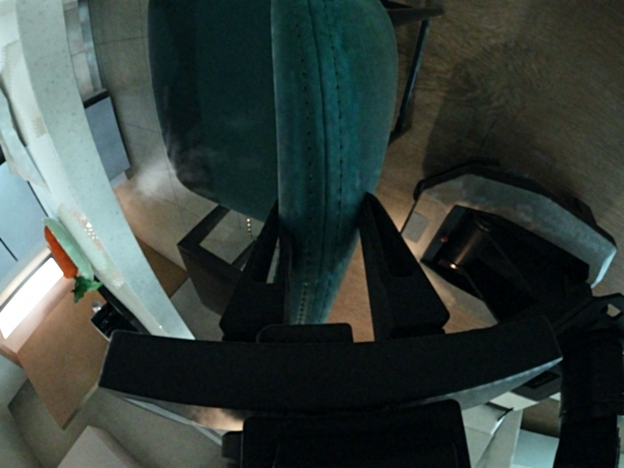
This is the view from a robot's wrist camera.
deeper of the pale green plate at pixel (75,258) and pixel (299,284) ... pale green plate at pixel (75,258)
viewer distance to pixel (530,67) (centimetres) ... 53.2
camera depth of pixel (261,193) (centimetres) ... 42.9
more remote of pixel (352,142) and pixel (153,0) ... pixel (153,0)
